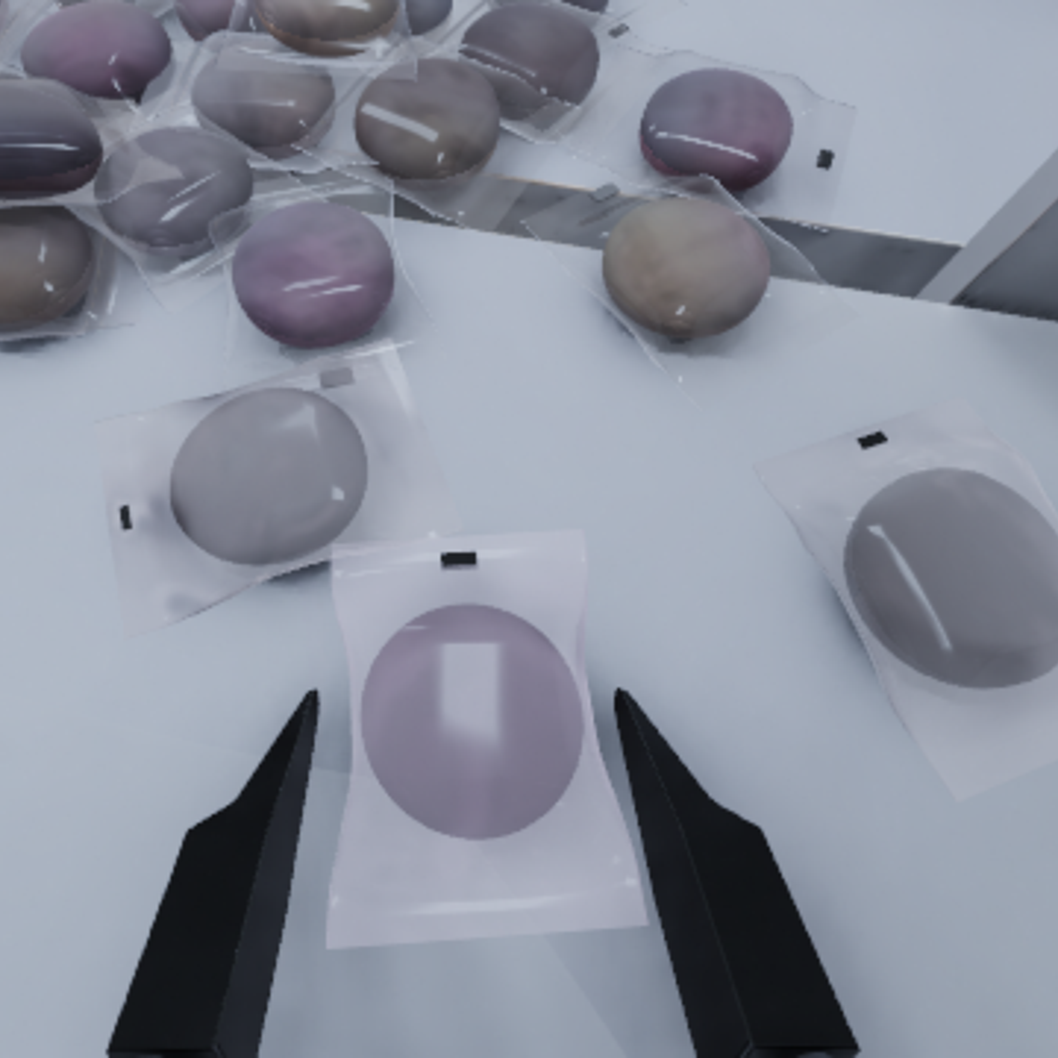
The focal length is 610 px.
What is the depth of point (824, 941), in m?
0.122
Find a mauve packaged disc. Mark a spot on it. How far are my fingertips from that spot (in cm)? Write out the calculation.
Where the fingertips would meet: pixel (467, 692), depth ≈ 12.5 cm
Mauve packaged disc: pixel (509, 724), depth ≈ 11.8 cm
Ahead = object depth - fingertip depth = 11.8 - 12.5 = -0.7 cm
Right of the fingertips ≈ 0.8 cm
Down from the fingertips ≈ 0.5 cm
Total distance = √(ahead² + right² + down²) = √((-0.7)² + 0.8² + 0.5²) = 1.2 cm
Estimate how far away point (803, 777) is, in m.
0.133
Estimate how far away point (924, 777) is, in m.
0.133
